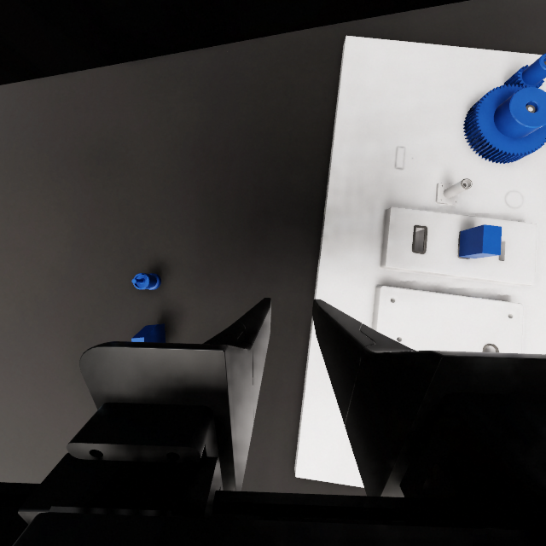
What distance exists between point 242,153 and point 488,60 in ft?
0.777

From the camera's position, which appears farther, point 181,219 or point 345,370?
point 181,219

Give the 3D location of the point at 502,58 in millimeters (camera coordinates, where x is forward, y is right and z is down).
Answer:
(161, 207, -193)

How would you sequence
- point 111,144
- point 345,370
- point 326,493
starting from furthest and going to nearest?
point 111,144 > point 326,493 > point 345,370

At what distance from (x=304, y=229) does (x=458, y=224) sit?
0.121 meters

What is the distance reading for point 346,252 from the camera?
0.152 metres

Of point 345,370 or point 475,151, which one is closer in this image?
point 345,370

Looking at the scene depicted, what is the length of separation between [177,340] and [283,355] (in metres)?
0.092

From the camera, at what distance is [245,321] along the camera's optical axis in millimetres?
72

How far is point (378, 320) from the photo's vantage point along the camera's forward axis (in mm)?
140

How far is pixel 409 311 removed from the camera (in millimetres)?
140

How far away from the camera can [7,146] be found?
16.9 cm

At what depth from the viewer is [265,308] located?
87 millimetres

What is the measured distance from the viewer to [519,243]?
14.2 centimetres

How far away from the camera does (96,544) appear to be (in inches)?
0.81

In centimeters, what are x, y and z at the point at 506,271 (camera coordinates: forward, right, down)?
(14.1, 18.3, -0.1)

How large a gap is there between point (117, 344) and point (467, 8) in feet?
1.213
